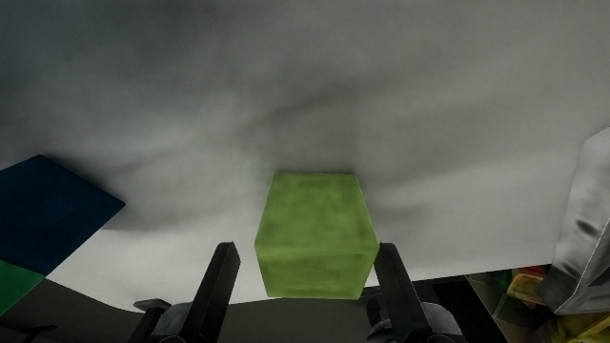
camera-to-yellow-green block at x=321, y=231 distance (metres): 0.087
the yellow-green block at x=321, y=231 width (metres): 0.053
